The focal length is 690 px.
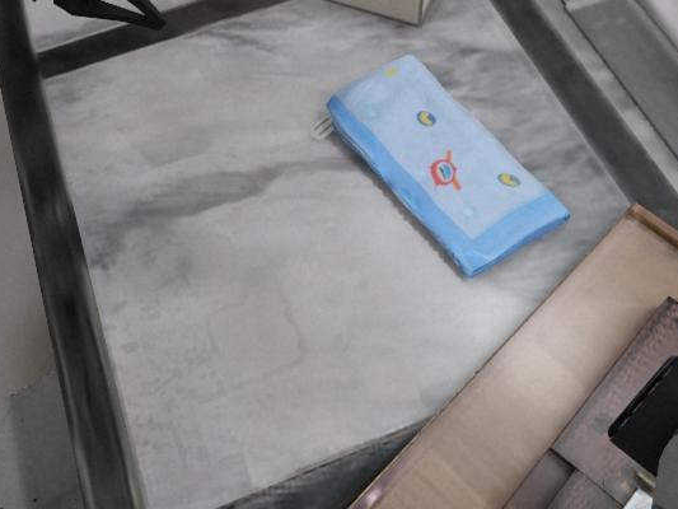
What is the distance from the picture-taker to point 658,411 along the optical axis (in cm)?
40.3

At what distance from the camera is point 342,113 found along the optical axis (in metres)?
0.744

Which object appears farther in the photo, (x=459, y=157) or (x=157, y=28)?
(x=459, y=157)

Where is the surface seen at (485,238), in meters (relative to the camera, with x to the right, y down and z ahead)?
(0.144, -0.016, 0.681)

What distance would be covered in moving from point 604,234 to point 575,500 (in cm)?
25.7

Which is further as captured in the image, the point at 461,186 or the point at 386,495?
the point at 461,186

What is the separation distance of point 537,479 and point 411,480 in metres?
0.104

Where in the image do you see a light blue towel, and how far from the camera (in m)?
(410, 117), 0.744 m

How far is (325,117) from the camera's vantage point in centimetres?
77.7

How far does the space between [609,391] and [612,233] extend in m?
0.174

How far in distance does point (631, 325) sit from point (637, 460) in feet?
0.862

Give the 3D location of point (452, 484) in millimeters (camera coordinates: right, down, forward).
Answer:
(96, 195, 587)

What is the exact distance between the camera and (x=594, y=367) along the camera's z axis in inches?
24.69

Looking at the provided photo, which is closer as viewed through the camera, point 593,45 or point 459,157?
point 459,157

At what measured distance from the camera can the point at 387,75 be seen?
29.90 inches

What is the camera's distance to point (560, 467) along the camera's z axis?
22.53 inches

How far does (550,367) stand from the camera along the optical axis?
62.9 cm

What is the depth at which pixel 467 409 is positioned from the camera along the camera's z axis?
616mm
